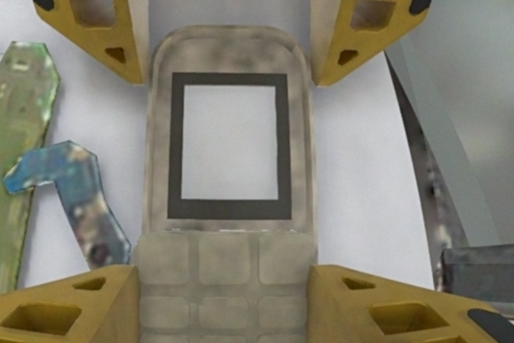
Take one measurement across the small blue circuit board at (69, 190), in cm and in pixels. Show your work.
Real size ≈ 4.1 cm
Opposite edges: (29, 152), (130, 247)
Size in the image = √((130 − 29)² + (247 − 152)²) = 139 px
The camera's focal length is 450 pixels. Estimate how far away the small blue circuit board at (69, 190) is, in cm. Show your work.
Depth = focal length × real size ÷ size in the image = 450 × 4.1 ÷ 139 = 13.3 cm
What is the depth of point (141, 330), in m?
0.091
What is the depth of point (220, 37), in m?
0.144
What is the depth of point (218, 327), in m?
0.089
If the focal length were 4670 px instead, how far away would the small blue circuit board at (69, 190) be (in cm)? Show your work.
Depth = focal length × real size ÷ size in the image = 4670 × 4.1 ÷ 139 = 137.7 cm
